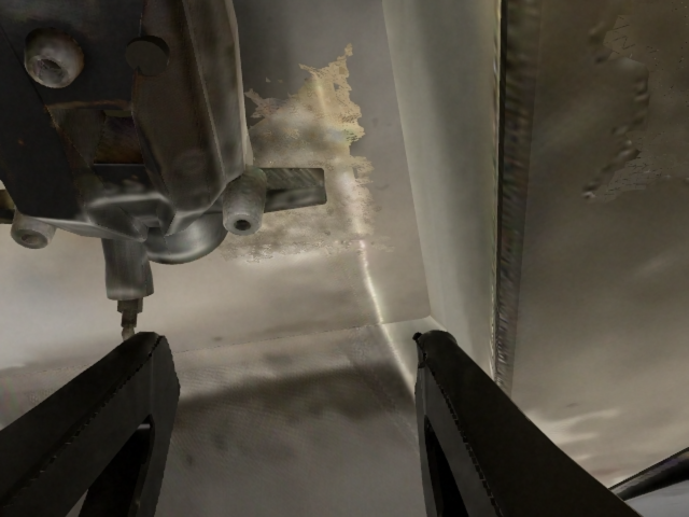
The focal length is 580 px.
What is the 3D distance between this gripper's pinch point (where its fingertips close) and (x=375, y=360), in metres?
0.331

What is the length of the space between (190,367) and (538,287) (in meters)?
0.378

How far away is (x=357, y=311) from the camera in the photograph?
0.414m

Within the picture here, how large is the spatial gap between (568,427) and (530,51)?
0.447 feet

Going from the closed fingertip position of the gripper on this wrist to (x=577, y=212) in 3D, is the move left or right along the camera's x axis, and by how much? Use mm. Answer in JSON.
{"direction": "right", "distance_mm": 45}

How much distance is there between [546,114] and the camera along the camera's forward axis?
75 millimetres

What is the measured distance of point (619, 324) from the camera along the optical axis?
0.403ft

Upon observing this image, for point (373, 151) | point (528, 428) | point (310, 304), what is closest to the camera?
point (528, 428)

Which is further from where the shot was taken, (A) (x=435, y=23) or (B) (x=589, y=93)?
(A) (x=435, y=23)

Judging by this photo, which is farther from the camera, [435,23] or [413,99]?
[413,99]

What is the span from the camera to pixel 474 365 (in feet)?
0.259

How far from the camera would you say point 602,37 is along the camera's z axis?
67mm

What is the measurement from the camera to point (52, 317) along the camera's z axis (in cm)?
39.5

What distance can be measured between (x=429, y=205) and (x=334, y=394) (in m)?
0.169

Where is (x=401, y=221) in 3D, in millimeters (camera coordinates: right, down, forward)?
(33, -22, 336)

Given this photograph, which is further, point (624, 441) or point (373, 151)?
point (373, 151)

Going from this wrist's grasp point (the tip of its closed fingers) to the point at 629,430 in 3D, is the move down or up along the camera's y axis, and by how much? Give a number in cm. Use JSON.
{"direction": "down", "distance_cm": 3.7}

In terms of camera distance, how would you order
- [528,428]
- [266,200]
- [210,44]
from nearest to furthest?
[528,428], [210,44], [266,200]

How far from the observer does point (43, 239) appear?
23.3 cm

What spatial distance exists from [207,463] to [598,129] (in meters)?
0.380

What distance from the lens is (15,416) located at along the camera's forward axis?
446 mm

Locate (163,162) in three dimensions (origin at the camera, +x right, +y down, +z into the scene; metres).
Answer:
(-0.061, -0.033, 0.195)

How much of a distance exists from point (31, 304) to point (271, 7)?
10.58 inches

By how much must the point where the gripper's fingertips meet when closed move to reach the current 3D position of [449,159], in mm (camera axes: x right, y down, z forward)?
(38, -45, 68)

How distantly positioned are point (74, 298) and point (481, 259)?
32.6cm

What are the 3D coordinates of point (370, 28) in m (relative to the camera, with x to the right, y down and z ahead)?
(0.011, -0.094, 0.236)

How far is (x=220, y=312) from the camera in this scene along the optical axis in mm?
403
